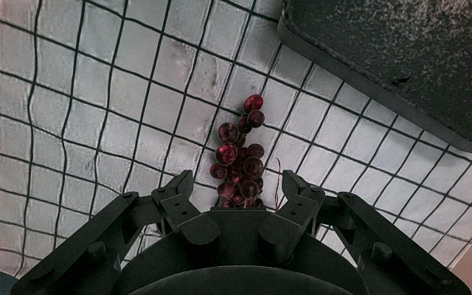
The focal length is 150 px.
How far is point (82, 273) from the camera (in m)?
0.06
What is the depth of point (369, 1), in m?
0.14
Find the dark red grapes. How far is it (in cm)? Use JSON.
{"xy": [228, 155], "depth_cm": 13.8}
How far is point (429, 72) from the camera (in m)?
0.16
